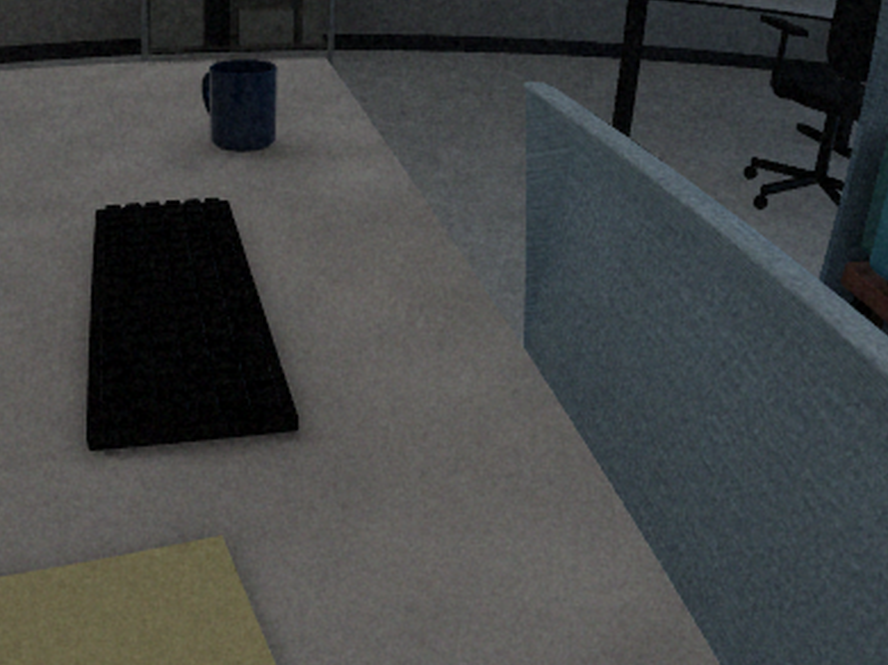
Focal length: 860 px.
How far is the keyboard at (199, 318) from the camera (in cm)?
63.4
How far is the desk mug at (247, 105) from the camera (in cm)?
103.4
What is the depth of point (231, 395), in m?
0.523
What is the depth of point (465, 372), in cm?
58.9
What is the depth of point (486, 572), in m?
0.420
